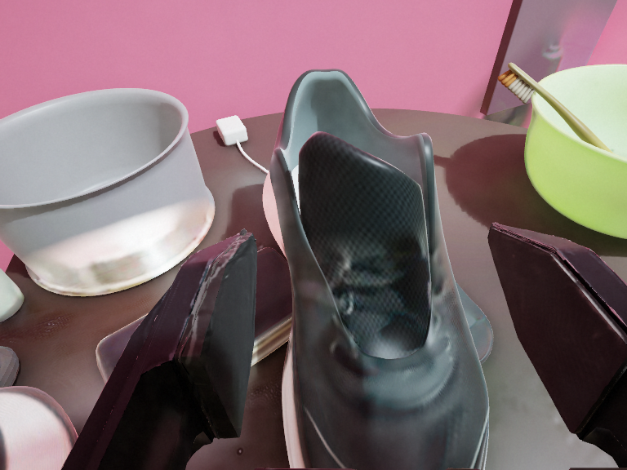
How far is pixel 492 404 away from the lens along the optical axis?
8.36 inches

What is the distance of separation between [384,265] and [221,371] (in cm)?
10.4

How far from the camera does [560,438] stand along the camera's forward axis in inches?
7.79

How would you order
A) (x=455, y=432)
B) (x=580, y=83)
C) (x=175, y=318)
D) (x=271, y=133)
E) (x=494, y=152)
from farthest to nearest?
(x=271, y=133)
(x=494, y=152)
(x=580, y=83)
(x=455, y=432)
(x=175, y=318)

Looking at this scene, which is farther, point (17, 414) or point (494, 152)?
point (494, 152)

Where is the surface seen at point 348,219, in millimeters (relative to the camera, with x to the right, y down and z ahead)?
(15, -7, 151)

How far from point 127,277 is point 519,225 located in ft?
1.109

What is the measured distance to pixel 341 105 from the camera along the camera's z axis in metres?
0.269

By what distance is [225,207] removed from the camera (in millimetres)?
355

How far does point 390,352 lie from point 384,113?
1.271ft

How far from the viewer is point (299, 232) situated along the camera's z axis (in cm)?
17.0

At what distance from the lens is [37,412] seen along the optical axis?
17.9 centimetres

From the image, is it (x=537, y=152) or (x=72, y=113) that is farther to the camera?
(x=72, y=113)

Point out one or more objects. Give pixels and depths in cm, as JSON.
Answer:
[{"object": "yellow toothbrush", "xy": [523, 87], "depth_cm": 29.9}, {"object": "white charger", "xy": [228, 130], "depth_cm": 42.6}, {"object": "black sneaker", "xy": [351, 356], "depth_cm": 16.2}, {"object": "pot", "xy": [95, 210], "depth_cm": 23.6}]

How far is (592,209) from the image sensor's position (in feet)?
0.881

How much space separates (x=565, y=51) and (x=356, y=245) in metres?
0.773

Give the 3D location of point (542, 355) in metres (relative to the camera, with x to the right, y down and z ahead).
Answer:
(0.050, 0.026, 0.078)

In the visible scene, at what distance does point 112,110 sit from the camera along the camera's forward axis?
346mm
